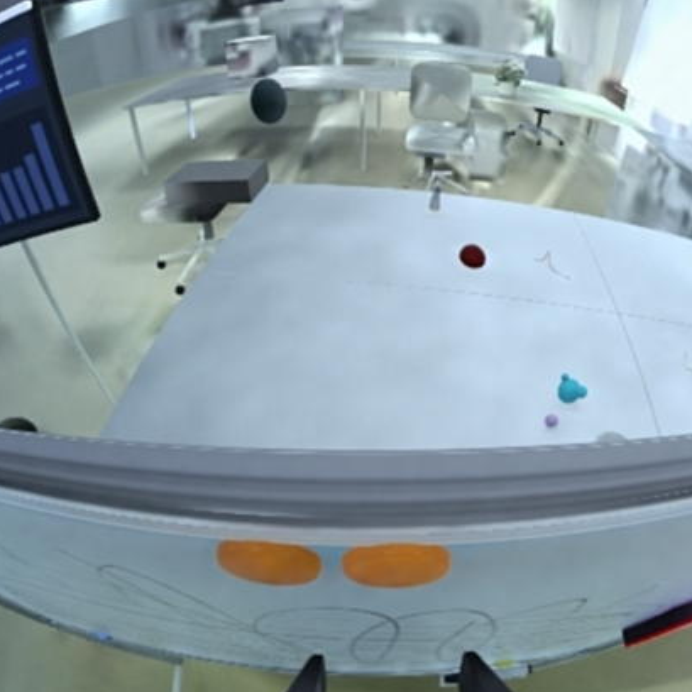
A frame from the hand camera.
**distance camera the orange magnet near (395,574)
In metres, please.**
0.093

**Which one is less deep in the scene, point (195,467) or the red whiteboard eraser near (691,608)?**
point (195,467)

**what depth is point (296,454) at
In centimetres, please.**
9.3

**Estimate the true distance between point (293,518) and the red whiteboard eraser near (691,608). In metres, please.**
0.363

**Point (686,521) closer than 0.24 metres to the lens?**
Yes

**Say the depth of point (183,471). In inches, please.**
3.5

